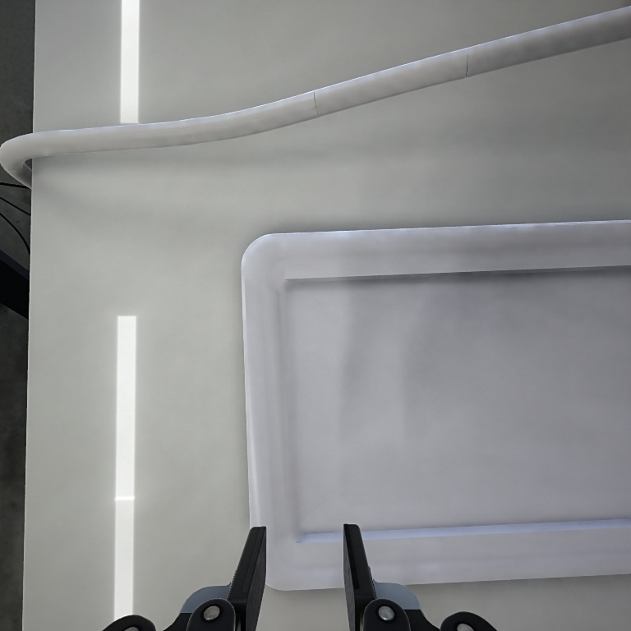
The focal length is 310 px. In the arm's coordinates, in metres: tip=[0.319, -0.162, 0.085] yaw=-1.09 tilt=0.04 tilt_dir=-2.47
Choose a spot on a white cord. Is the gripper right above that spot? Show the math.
White cord: at (118, 137)
Spot straight below the gripper: (307, 478)
Gap right in the picture ~ -0.095 m
Gap up in the picture ~ 0.185 m
Picture right, in the arm's axes = (cos(yaw), sin(yaw)) = (cos(-1.09), sin(-1.09)) = (0.462, -0.887)
Picture up, in the arm's axes = (-sin(yaw), cos(yaw)) = (0.887, 0.462)
Move = gap right * picture right + gap up * picture up = -0.095 * (0.462, -0.887) + 0.185 * (0.887, 0.462) = (0.120, 0.170) m
Goal = tip + move = (0.319, -0.162) + (0.120, 0.170) = (0.439, 0.008) m
Distance to move = sqrt(0.120**2 + 0.170**2) = 0.208 m
Lined up (within 0.02 m)? 0.208 >= 0.02, so no
